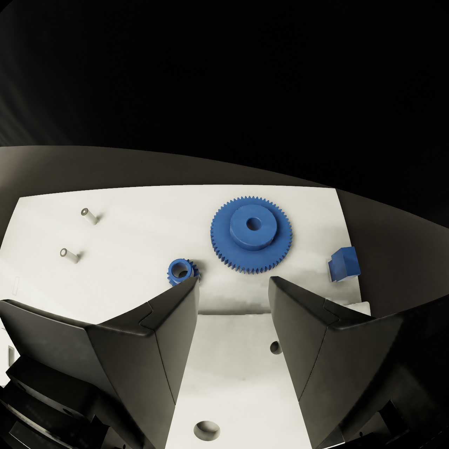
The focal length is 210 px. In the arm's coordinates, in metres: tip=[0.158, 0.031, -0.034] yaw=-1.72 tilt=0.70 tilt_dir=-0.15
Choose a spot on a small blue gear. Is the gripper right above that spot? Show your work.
Small blue gear: pixel (192, 271)
Spot straight below the gripper: (230, 301)
Error right in the picture ≈ -0.025 m
Error up in the picture ≈ 0.017 m
Picture right, in the arm's axes = (cos(yaw), sin(yaw)) = (cos(-1.72), sin(-1.72)) = (-0.149, -0.989)
Picture up, in the arm's axes = (-sin(yaw), cos(yaw)) = (0.989, -0.149)
Move = error right × picture right + error up × picture up = -0.025 × (-0.149, -0.989) + 0.017 × (0.989, -0.149) = (0.021, 0.022) m
Goal = tip + move = (0.158, 0.031) + (0.021, 0.022) = (0.179, 0.053) m
Distance to move = √(0.021² + 0.022²) = 0.030 m
Lined up (within 0.02 m)? 0.030 ≥ 0.02, so no
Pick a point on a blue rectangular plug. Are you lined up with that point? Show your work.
Blue rectangular plug: pixel (343, 264)
Spot straight below the gripper: (230, 301)
Error right in the picture ≈ 0.077 m
Error up in the picture ≈ 0.017 m
Picture right, in the arm's axes = (cos(yaw), sin(yaw)) = (cos(-1.72), sin(-1.72)) = (-0.149, -0.989)
Picture up, in the arm's axes = (-sin(yaw), cos(yaw)) = (0.989, -0.149)
Move = error right × picture right + error up × picture up = 0.077 × (-0.149, -0.989) + 0.017 × (0.989, -0.149) = (0.005, -0.079) m
Goal = tip + move = (0.158, 0.031) + (0.005, -0.079) = (0.163, -0.048) m
Distance to move = √(0.005² + (-0.079)²) = 0.079 m
Lined up (within 0.02 m)? 0.079 ≥ 0.02, so no
